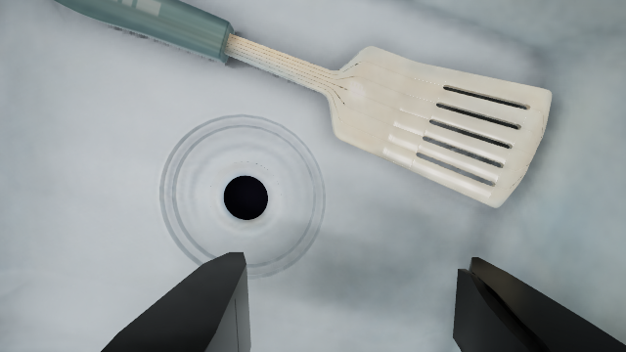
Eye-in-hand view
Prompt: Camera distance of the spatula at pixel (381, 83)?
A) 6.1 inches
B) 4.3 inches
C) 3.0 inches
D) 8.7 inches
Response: B)

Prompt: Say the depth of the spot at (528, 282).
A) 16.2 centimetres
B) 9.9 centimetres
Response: B)

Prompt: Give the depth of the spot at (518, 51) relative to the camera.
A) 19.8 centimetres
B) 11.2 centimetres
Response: B)

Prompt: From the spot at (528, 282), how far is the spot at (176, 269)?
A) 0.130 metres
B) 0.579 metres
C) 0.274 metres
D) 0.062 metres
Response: A)

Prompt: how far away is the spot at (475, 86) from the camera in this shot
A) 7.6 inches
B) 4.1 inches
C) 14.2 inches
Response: B)

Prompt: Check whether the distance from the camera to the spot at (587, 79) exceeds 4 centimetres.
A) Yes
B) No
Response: A)

